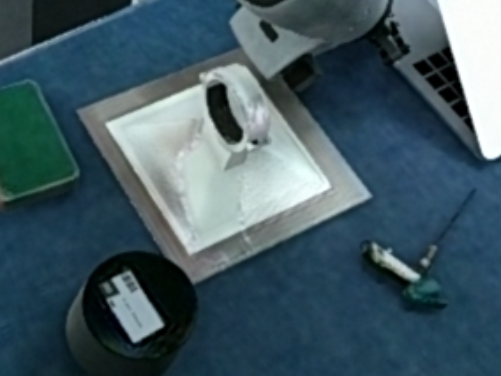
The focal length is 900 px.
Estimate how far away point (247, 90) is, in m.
0.70
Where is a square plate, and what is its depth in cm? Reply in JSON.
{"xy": [221, 145], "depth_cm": 75.9}
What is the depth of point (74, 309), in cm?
66.9
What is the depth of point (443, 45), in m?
0.90
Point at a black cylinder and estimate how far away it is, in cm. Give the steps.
Pixel: (117, 330)
Opposite edges: (83, 287), (181, 349)
Apparent size = √((181 − 83)² + (349 − 287)²) = 116 px
Actual size ≈ 8.1 cm
Depth = focal length × actual size ÷ apparent size = 900 × 8.1 ÷ 116 = 62.8 cm
